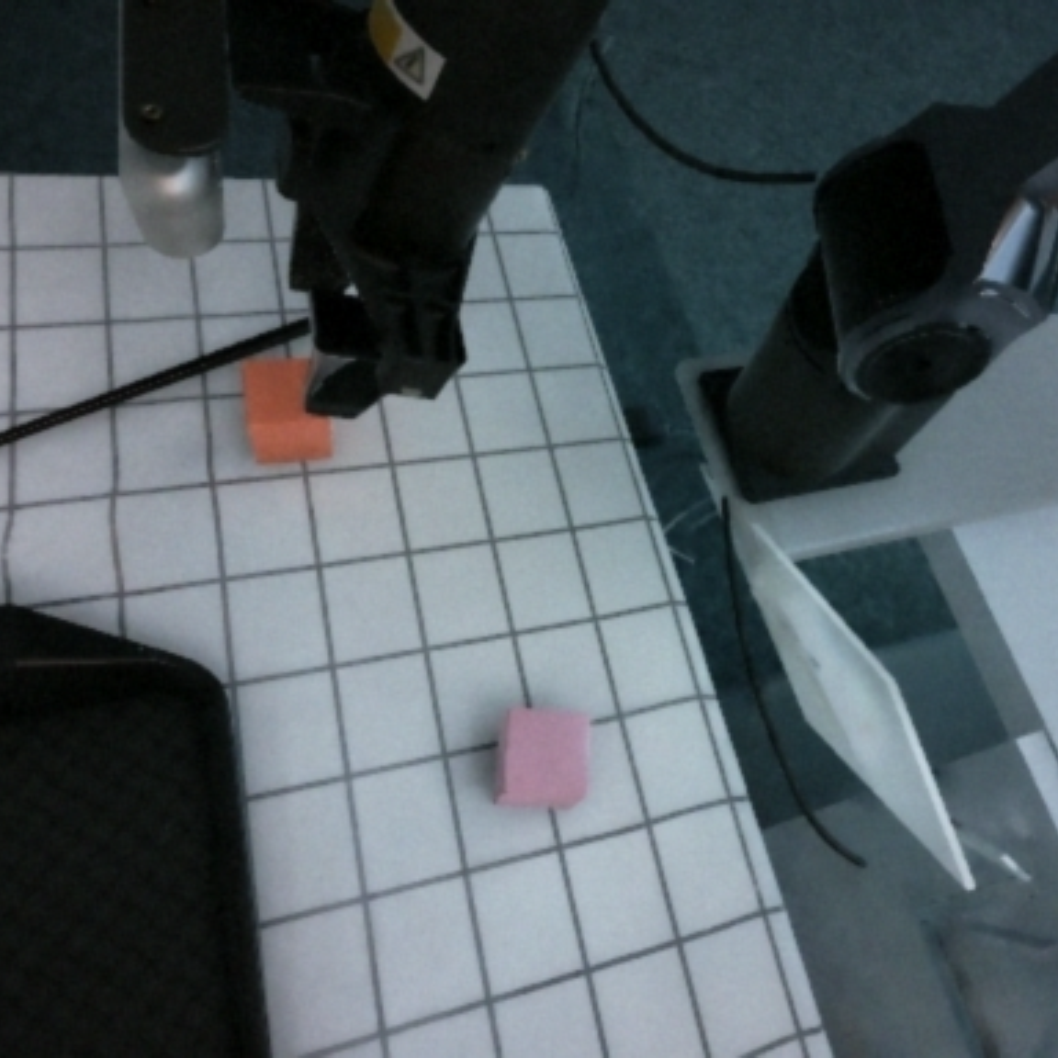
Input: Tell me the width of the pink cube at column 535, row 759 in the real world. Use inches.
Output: 1.5
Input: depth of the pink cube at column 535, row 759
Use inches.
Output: 13.8
